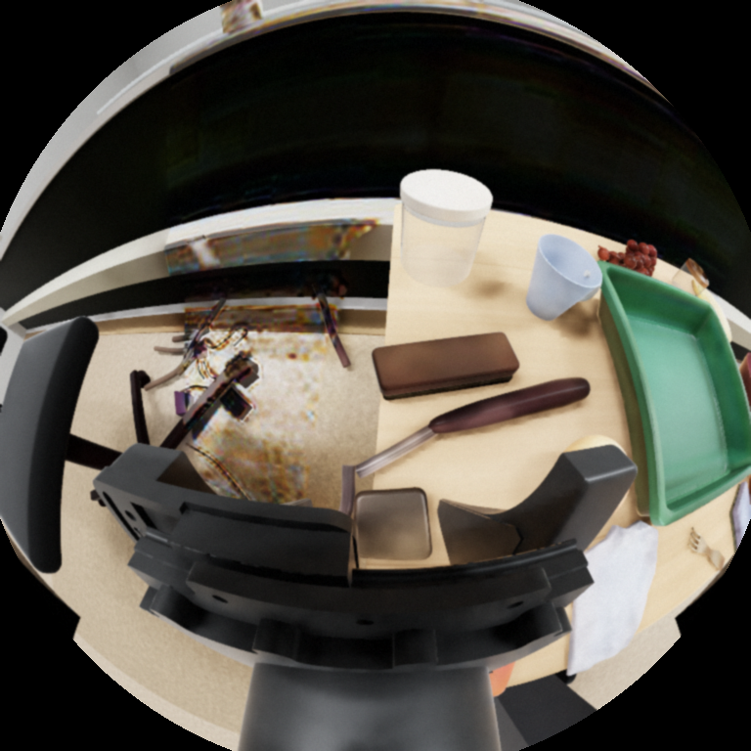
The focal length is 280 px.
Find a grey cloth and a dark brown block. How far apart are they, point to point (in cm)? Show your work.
Grey cloth: at (617, 565), depth ≈ 14.1 cm
Dark brown block: at (413, 360), depth ≈ 21.5 cm
Difference across the image ≈ 27.1 cm
Depth difference = 21.5 - 14.1 = 7.4 cm
Distance = sqrt(difference across the image^2 + depth difference^2) = sqrt(27.1^2 + 7.4^2) = 28.1 cm
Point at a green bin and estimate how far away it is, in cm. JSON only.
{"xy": [647, 346], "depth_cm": 23.7}
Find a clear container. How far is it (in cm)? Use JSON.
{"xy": [442, 250], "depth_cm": 22.9}
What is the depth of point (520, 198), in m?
0.449
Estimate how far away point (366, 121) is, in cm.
35.0
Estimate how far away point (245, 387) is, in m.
0.733
